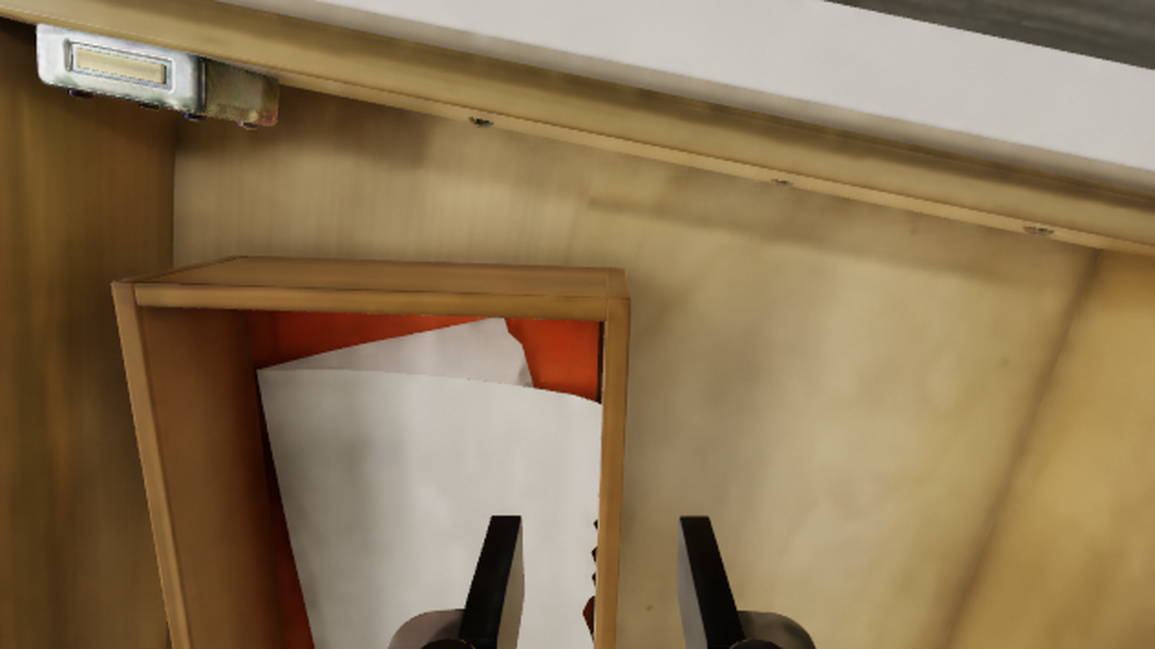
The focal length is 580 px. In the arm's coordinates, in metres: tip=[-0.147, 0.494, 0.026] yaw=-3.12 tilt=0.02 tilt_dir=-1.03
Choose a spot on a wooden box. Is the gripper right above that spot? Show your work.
Wooden box: pixel (181, 470)
Where the gripper would land: (602, 454)
Error right in the image ≈ -0.139 m
Error up in the image ≈ -0.010 m
Image right, in the arm's axes = (cos(yaw), sin(yaw)) = (cos(-3.12), sin(-3.12)) = (-1.000, -0.022)
Image up, in the arm's axes = (-sin(yaw), cos(yaw)) = (0.022, -1.000)
Move = error right × image right + error up × image up = -0.139 × (-1.000, -0.022) + (-0.010) × (0.022, -1.000) = (0.139, 0.013) m
New position = tip + move = (-0.147, 0.494) + (0.139, 0.013) = (-0.008, 0.507) m
Length of the move = √(0.139² + 0.013²) = 0.140 m
Lined up (within 0.02 m)? 0.140 ≥ 0.02, so no
